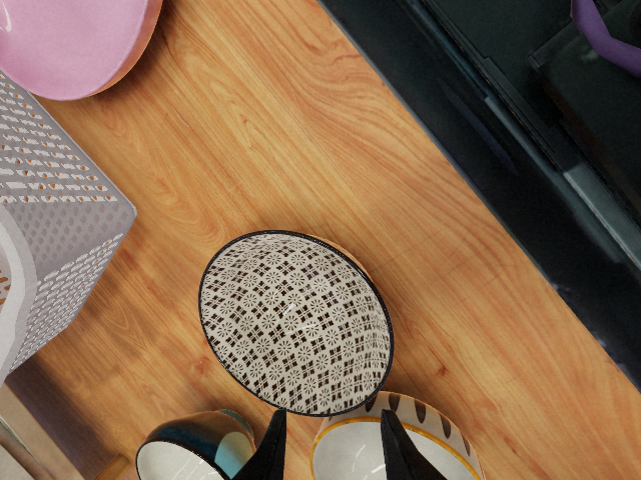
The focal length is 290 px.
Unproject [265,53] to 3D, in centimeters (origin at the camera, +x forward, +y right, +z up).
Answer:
(18.2, -3.4, 11.7)

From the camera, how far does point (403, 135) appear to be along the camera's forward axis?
0.562 ft

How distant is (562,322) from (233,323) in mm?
204

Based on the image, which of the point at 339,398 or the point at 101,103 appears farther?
the point at 101,103

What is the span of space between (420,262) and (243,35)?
0.600ft

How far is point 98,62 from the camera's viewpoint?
0.214 metres

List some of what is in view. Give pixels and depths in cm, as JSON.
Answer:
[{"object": "white shelf rack", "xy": [32, 429], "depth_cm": 33.5}]

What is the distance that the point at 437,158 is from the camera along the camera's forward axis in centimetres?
16.9

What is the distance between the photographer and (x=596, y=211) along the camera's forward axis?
151 mm

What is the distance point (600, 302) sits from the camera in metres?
0.172

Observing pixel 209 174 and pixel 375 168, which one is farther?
pixel 209 174

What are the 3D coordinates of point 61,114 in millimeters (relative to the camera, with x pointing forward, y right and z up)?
(251, -223, 108)

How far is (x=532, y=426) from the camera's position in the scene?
0.651 ft

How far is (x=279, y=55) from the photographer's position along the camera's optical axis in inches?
7.09

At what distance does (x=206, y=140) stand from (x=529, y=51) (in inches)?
7.82

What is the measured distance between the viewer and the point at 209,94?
0.664 feet

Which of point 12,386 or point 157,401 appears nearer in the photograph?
point 157,401

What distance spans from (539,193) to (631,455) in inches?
6.99
